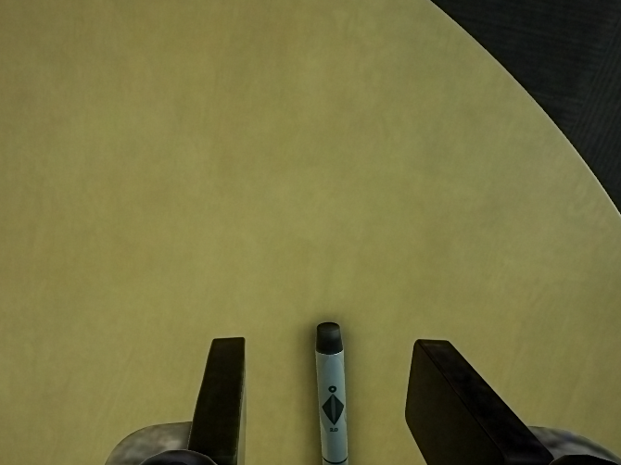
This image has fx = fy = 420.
Q: in the gripper frame, how should the end effector translate to align with the spot at pixel <378, 188>?
Centering the claw on the spot at pixel <378, 188> means moving it 0.04 metres to the right and 0.03 metres up.
Give the two-axis move, ignoring depth, that centers the gripper on the marker near <331, 461>.
Centering the claw on the marker near <331, 461> means moving it 0.03 metres to the right and 0.13 metres down.
Tool tip moves 0.05 metres along its heading. Still short of the marker near <331, 461> afterwards?
yes
Lateral offset, tool tip to the spot at pixel <396, 69>?
The lateral offset of the spot at pixel <396, 69> from the gripper fingertips is 0.05 metres to the right.
